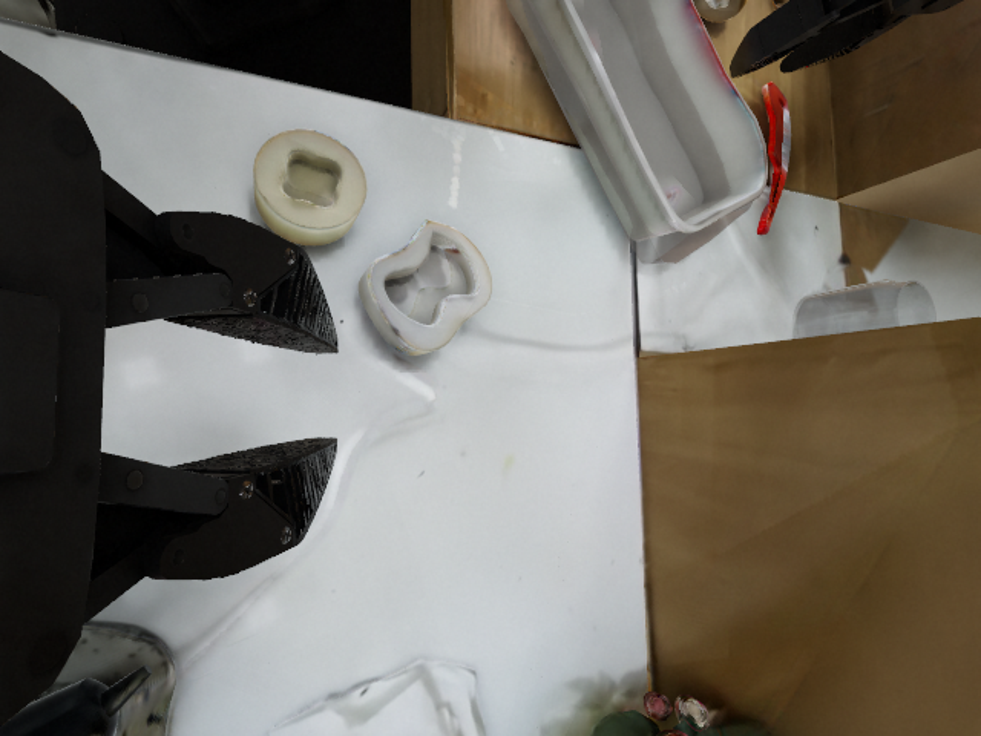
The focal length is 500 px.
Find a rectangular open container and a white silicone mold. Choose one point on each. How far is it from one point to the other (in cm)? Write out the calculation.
Rectangular open container: pixel (672, 120), depth ≈ 43.4 cm
White silicone mold: pixel (413, 282), depth ≈ 34.6 cm
Difference in the image plane ≈ 26.2 cm
Depth difference = 43.4 − 34.6 = 8.8 cm
Straight-line distance = √(difference in the image plane² + depth difference²) = √(26.2² + 8.8²) = 27.6 cm
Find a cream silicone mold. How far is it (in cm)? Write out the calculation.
Pixel: (307, 207)
Edge pixels: (310, 128), (310, 244)
Size in pixels = 244 − 128 = 116 px
Real size ≈ 7.0 cm
Depth = focal length × real size ÷ size in pixels = 500 × 7.0 ÷ 116 = 30.2 cm
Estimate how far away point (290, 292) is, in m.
0.15
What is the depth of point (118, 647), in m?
0.27
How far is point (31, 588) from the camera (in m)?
0.06
